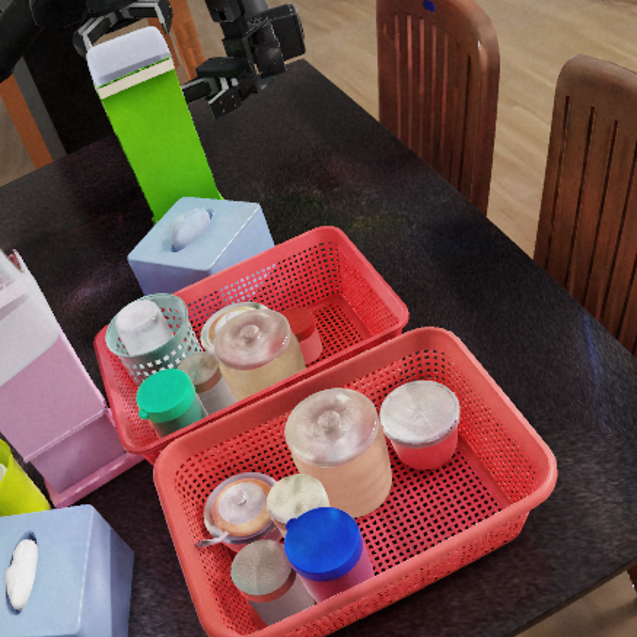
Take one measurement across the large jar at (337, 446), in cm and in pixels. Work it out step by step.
Physical span ~ 12.1 cm
Edges: (318, 392), (363, 515)
Span in pixels = sqrt((363 - 318)**2 + (515 - 392)**2) = 131 px
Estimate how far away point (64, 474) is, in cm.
73.4
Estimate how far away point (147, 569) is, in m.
0.677
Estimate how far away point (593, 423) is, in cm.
70.2
